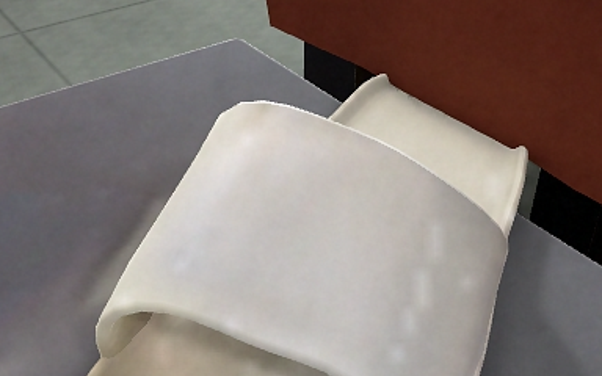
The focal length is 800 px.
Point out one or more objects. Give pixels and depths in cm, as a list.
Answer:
- white slipper (392,248): 22.2 cm

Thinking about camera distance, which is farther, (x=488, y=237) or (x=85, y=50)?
(x=85, y=50)

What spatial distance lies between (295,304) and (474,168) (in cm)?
13.4

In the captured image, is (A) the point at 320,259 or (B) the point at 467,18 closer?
(A) the point at 320,259

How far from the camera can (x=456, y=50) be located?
0.33 m

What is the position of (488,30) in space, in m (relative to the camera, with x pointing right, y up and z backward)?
(0.074, 0.063, -0.314)

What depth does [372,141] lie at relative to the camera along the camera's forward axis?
239 mm

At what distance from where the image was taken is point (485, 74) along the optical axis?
32.4cm

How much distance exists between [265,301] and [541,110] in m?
0.15

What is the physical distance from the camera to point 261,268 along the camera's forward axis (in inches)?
8.51

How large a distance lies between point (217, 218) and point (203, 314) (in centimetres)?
3.0

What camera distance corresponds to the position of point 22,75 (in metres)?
1.74

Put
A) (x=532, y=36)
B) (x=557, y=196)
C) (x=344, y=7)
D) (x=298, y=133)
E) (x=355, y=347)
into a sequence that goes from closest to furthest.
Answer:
1. (x=355, y=347)
2. (x=298, y=133)
3. (x=532, y=36)
4. (x=344, y=7)
5. (x=557, y=196)

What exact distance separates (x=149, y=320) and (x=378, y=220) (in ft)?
0.26

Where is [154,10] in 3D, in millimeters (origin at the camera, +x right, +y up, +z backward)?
(-371, 451, -2022)

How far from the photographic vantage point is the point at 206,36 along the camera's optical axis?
190.4 centimetres

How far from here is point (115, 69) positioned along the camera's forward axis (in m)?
1.77

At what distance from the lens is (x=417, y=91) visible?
35.7 centimetres
